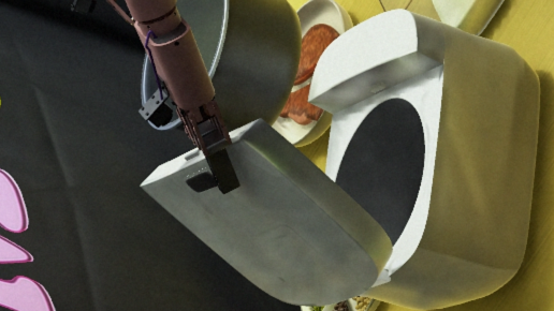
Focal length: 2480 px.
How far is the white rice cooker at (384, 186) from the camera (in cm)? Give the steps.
Physical size ≈ 39.4 cm
Opposite edges: (252, 282), (537, 77)
Apparent size = √((537 - 252)² + (282 - 77)²) = 351 px
Depth = focal length × physical size / apparent size = 2480 × 39.4 / 351 = 278.4 cm
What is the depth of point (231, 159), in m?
2.607
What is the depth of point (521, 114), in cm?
275.1
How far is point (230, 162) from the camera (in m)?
2.589
